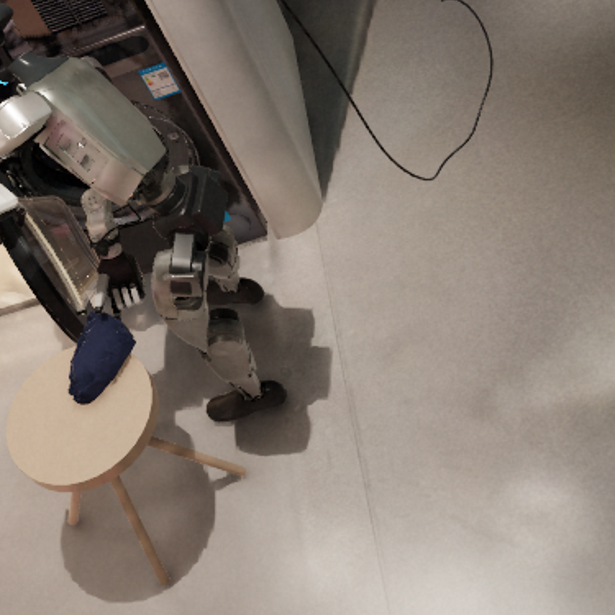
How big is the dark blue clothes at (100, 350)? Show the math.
Real span ≈ 20.2 cm
Opposite edges: (75, 401), (116, 319)
Span in the image = sqrt((116 - 75)^2 + (401 - 319)^2) = 92 px
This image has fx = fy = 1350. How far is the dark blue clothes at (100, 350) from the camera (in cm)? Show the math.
Distance from the camera = focal length * real span / span in the image = 1350 * 20.2 / 92 = 296.4 cm
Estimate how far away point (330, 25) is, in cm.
401.2
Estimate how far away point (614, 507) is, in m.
2.931
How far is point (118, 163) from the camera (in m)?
2.636
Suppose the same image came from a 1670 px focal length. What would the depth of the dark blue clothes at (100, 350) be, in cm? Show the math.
Distance from the camera = focal length * real span / span in the image = 1670 * 20.2 / 92 = 366.7 cm
